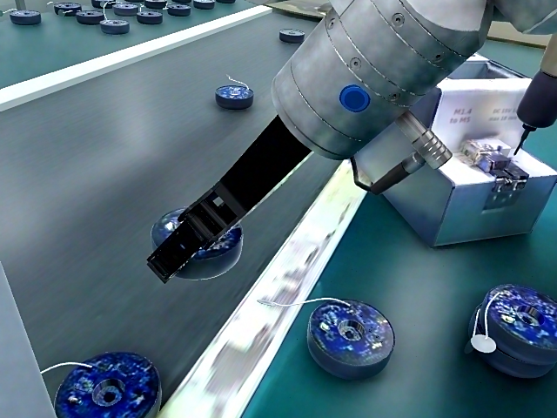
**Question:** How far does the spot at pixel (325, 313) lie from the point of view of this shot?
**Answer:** I'd estimate 35 centimeters.

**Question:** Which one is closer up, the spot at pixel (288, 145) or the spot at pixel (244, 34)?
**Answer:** Going with the spot at pixel (288, 145).

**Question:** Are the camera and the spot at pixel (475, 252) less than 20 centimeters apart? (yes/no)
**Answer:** no

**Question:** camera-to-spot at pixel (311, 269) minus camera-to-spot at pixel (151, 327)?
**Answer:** My estimate is 5 centimeters.

